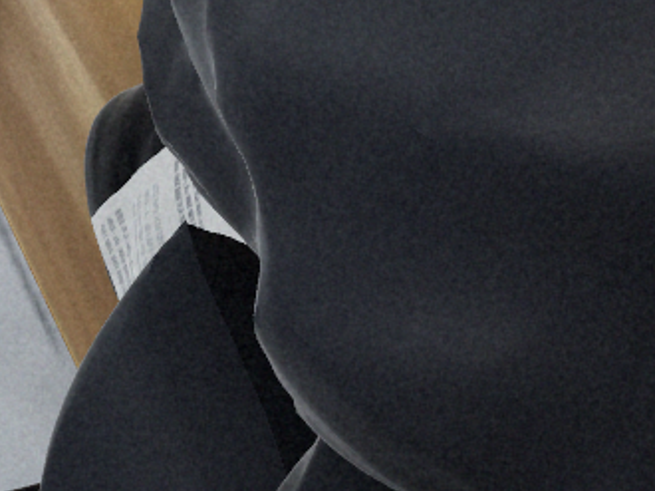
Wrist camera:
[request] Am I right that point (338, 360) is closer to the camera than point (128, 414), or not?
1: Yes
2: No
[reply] 1
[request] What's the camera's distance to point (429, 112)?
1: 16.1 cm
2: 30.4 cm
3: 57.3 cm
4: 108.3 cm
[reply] 1
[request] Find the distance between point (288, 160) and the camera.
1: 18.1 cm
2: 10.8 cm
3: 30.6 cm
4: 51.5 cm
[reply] 1
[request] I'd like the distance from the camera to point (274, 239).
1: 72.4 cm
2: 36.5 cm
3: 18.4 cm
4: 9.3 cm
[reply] 3
